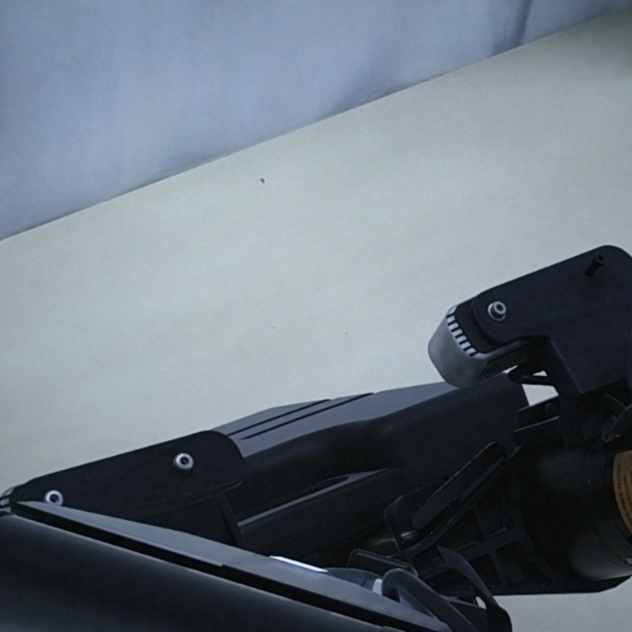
From the spot at pixel (404, 34), how far is the spot at pixel (20, 476) (metres)? A rough figure will do.
About 0.5 m.

From the spot at pixel (16, 163), how far is the spot at pixel (372, 314) (metres)? A rough figure will do.
About 0.2 m.

From the spot at pixel (620, 134), how far is the spot at pixel (193, 29) (metres)? A rough figure will do.
About 0.3 m.

please estimate depth for the spot at pixel (193, 29)
Answer in metres. A rough figure will do.
About 1.3 m.

